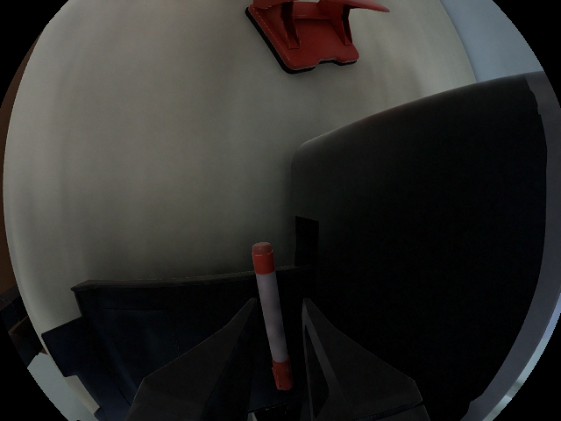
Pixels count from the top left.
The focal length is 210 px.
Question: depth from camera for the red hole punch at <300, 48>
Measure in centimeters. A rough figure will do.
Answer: 15 cm

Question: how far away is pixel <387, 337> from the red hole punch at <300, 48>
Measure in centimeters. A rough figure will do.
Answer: 22 cm

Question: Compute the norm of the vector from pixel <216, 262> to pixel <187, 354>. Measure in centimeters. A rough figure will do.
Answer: 11 cm

